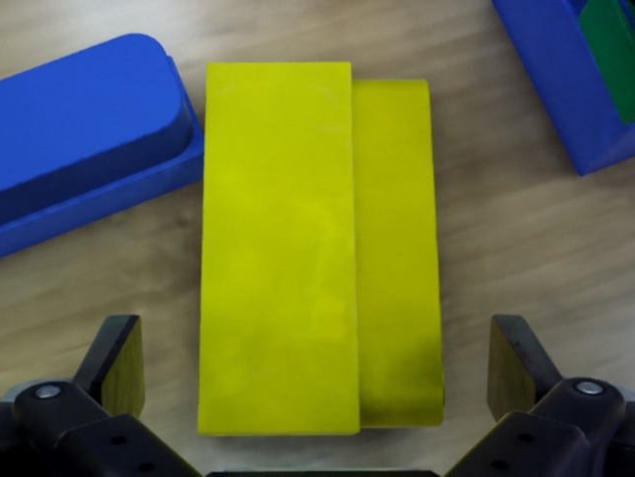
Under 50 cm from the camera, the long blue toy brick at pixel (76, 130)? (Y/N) Y.
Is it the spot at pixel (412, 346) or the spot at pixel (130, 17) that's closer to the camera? The spot at pixel (412, 346).
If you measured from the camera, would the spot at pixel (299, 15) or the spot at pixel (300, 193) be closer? The spot at pixel (300, 193).
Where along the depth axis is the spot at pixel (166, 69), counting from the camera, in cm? ~20.1 cm.
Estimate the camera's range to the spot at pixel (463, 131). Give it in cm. ~24.1 cm.
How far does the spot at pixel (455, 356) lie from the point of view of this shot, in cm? ~22.4 cm.
